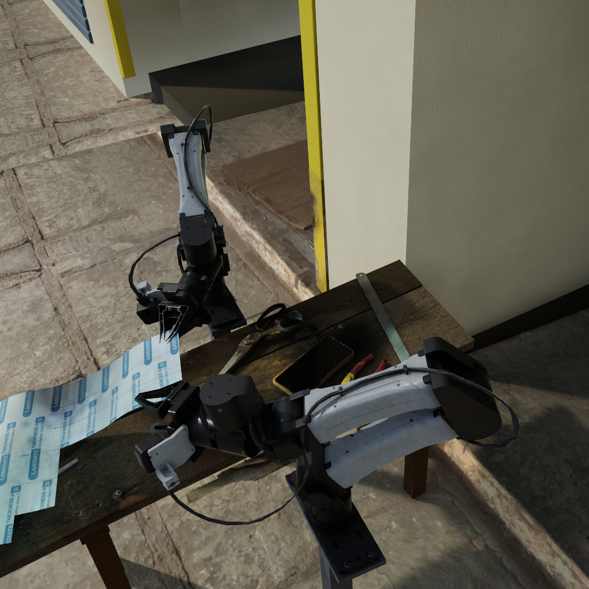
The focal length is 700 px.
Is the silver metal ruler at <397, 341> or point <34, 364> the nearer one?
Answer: the silver metal ruler at <397, 341>
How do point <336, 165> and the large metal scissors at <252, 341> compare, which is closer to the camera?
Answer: the large metal scissors at <252, 341>
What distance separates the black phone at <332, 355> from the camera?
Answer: 1.41 m
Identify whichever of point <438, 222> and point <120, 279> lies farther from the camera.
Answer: point <120, 279>
